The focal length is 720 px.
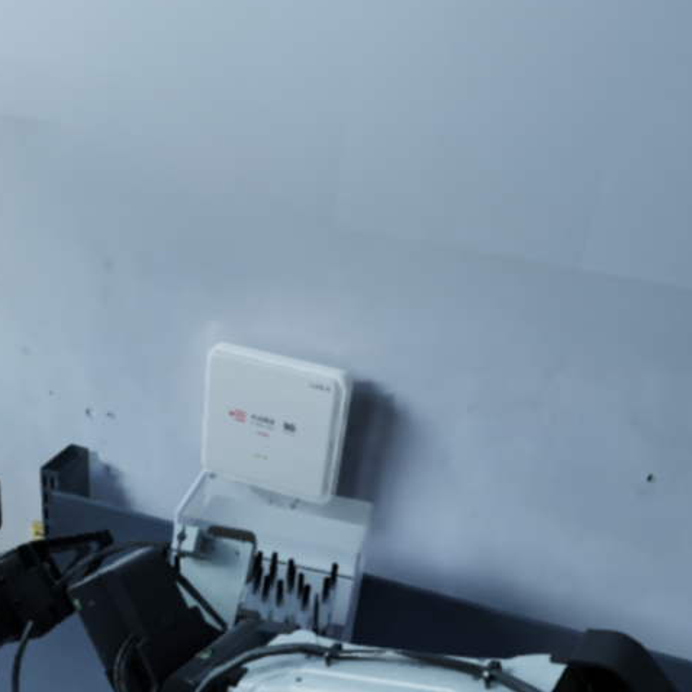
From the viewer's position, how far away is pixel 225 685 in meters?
0.387

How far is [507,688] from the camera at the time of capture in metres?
0.313

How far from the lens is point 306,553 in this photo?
0.725 meters

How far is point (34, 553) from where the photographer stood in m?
0.542

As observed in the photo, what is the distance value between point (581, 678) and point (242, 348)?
22.44 inches

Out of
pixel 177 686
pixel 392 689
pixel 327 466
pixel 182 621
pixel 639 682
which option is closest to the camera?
pixel 639 682

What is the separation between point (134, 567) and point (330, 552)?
0.310 m

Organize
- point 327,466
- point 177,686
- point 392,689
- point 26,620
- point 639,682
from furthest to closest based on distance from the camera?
point 327,466 → point 26,620 → point 177,686 → point 392,689 → point 639,682

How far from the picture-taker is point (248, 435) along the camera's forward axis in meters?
0.839

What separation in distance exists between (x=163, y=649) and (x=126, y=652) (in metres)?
0.022

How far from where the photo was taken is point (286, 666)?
1.263 feet

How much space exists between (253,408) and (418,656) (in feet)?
1.657

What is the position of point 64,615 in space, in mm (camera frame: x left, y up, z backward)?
(219, -211, -542)

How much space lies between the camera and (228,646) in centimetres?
42.9

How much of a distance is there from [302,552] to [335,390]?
0.577 ft

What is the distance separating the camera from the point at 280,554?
2.351 feet

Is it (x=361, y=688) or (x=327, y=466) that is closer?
(x=361, y=688)

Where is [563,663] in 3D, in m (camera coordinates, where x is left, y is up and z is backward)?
(-0.097, -0.142, -0.320)

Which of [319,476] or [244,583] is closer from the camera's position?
[244,583]

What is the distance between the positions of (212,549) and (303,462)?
267 mm

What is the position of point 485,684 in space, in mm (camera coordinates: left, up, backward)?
(-62, -151, -318)

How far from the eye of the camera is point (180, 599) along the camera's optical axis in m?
0.468

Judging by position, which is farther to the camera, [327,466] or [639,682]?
[327,466]
